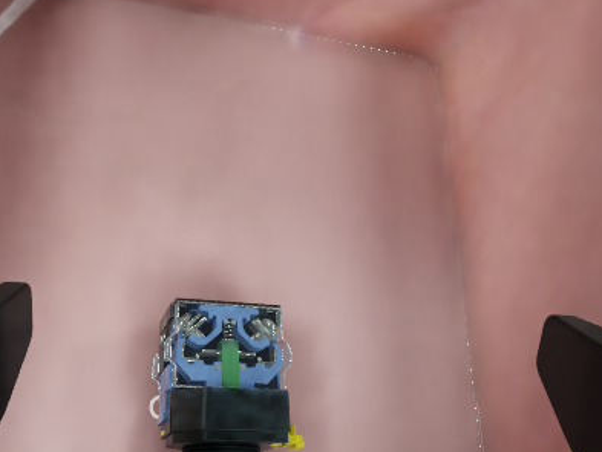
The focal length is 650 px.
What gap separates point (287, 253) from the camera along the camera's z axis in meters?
0.227

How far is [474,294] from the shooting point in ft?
0.803

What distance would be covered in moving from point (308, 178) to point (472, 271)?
6.8 centimetres

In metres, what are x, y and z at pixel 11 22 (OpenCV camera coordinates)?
(-0.104, -0.073, 0.218)

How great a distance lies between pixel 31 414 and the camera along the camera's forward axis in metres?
0.181

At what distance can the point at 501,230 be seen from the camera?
0.235 meters

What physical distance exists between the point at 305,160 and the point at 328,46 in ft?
0.183

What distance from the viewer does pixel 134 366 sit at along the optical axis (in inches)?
7.70

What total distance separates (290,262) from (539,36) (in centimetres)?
11.5

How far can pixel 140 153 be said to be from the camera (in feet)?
0.717

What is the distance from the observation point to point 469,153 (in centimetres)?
25.7

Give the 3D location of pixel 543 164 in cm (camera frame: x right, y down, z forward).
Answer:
(7.8, -2.1, 22.1)

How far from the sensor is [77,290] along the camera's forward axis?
0.646 ft

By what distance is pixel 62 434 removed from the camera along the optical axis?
7.18 inches

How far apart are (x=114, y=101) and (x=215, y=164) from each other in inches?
1.67

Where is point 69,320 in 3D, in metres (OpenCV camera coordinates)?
(-0.071, 0.029, 0.193)

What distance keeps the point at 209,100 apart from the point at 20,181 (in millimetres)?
74
